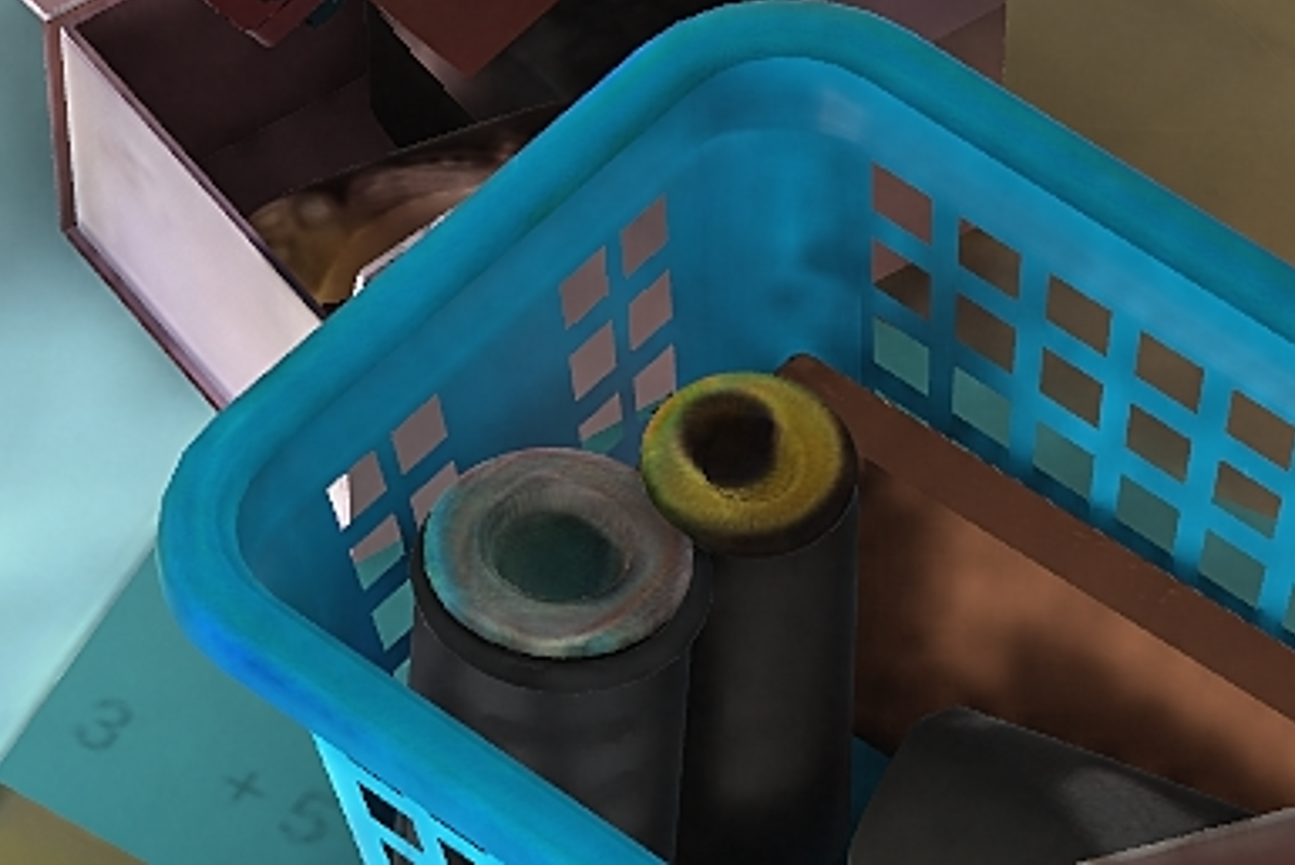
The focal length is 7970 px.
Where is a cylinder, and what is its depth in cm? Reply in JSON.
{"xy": [506, 546], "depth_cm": 130.9}
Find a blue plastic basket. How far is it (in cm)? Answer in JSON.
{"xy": [260, 526], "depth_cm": 131.3}
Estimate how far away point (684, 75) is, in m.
1.355
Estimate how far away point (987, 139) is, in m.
1.341
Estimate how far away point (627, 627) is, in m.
1.292
